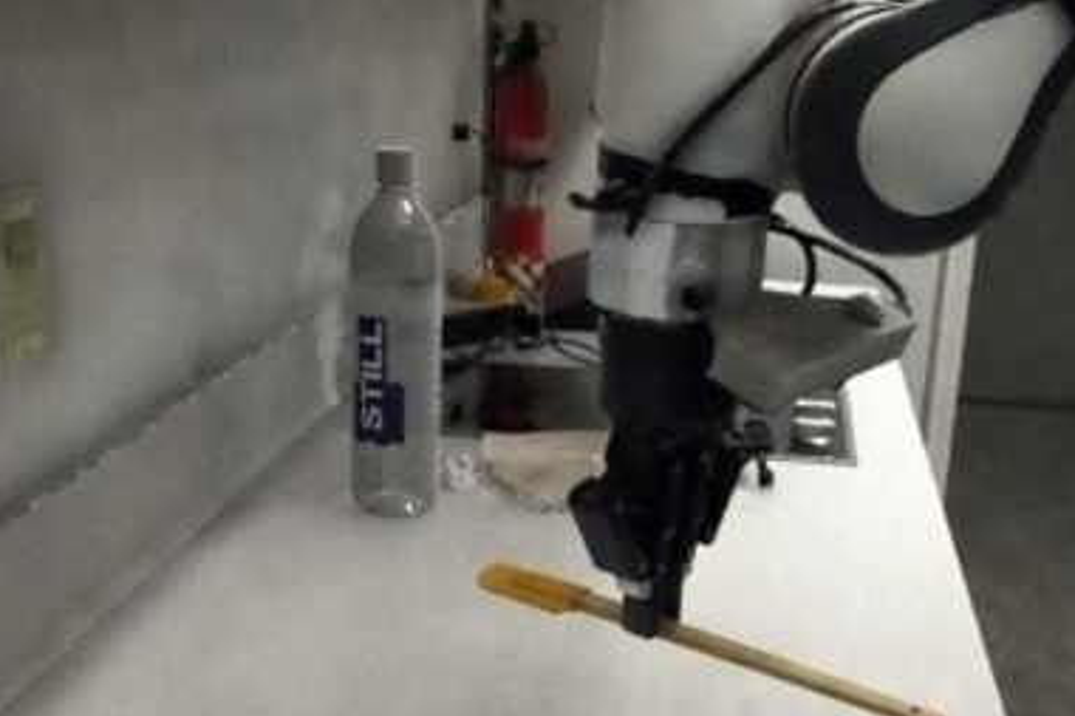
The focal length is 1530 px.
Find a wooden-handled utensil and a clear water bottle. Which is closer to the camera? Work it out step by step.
Wooden-handled utensil: at (725, 649), depth ≈ 80.8 cm
Clear water bottle: at (400, 485), depth ≈ 124.6 cm
Comparison: 80.8 < 124.6
Closer: wooden-handled utensil
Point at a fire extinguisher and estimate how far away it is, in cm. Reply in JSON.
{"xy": [513, 174], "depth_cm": 215.5}
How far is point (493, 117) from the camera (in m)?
2.15
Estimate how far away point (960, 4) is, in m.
0.61
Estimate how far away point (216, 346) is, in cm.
130.3
